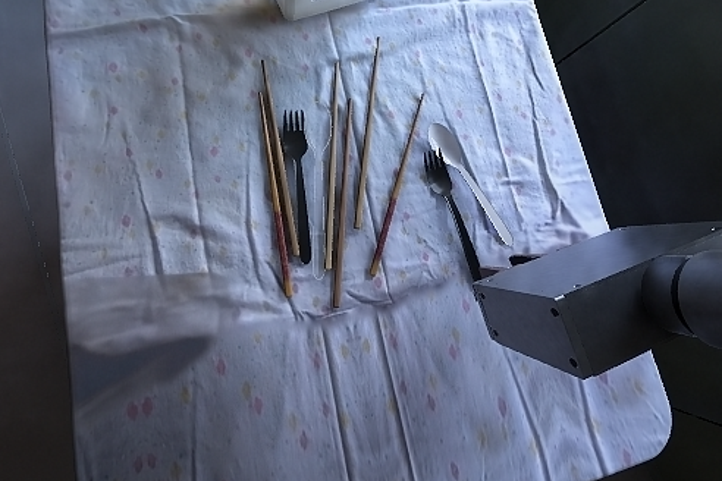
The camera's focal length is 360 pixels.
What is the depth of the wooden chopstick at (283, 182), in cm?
42.0
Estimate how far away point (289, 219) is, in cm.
39.1
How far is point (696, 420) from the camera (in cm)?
84.3
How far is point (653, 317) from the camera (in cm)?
19.6
